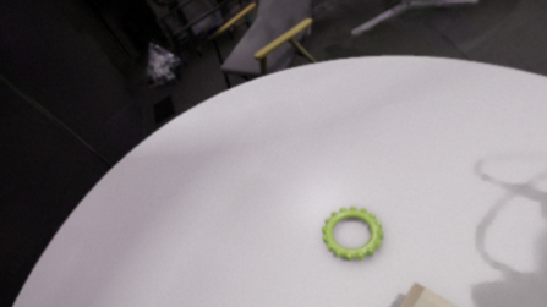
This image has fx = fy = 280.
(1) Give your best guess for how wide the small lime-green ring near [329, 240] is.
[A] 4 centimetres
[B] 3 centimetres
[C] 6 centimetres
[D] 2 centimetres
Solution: C
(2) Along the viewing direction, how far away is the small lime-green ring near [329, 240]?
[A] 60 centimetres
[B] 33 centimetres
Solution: B
